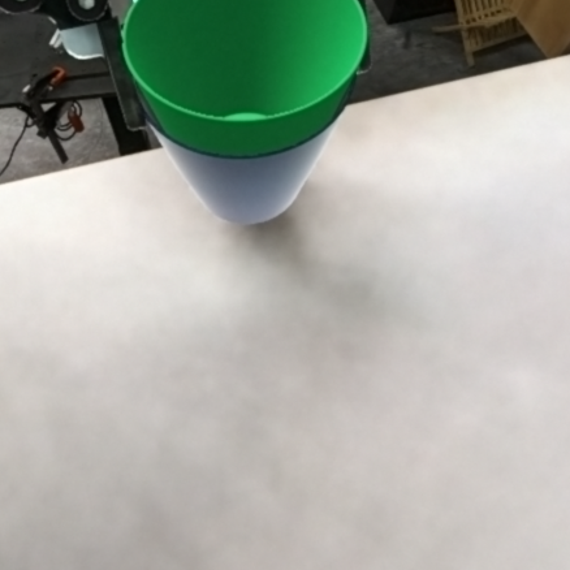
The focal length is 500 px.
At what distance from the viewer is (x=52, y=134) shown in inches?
38.71

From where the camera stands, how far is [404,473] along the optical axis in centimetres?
22.3

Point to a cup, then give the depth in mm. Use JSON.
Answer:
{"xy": [219, 181], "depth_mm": 171}

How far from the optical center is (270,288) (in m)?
0.244

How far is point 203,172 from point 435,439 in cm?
14.3

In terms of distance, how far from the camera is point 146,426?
21.9cm

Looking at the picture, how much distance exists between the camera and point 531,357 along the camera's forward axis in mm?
243

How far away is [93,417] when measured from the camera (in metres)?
0.219

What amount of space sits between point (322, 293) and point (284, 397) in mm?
49

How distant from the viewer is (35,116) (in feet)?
3.061

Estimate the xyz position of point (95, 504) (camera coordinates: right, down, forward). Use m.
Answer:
(-0.076, 0.078, 0.209)

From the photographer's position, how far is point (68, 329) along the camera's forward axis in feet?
0.752

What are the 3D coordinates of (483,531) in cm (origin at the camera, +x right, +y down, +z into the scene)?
(6.8, 8.2, 22.0)
